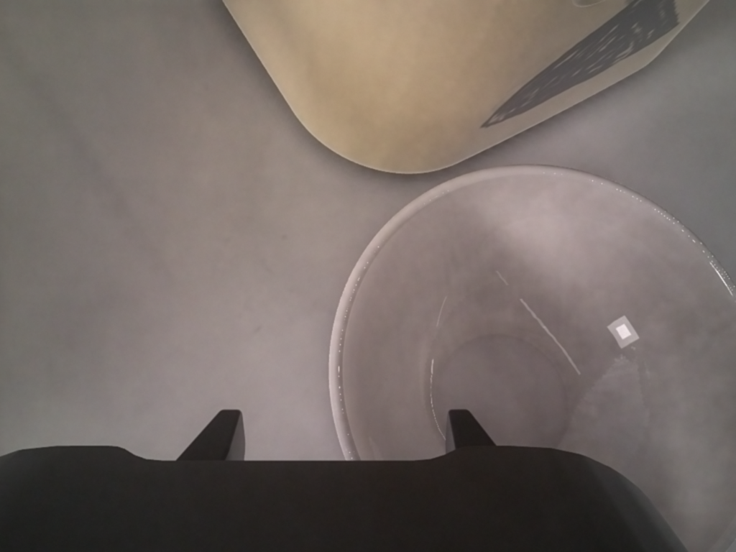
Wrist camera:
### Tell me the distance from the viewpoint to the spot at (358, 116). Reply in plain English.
The spot at (358, 116) is at a depth of 8.8 inches.

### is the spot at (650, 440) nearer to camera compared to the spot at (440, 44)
no

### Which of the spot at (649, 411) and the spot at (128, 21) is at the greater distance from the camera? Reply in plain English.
Seen from the camera, of the spot at (649, 411) and the spot at (128, 21) the further one is the spot at (128, 21).

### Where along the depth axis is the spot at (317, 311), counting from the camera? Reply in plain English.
Seen from the camera, the spot at (317, 311) lies at a depth of 9.7 inches.

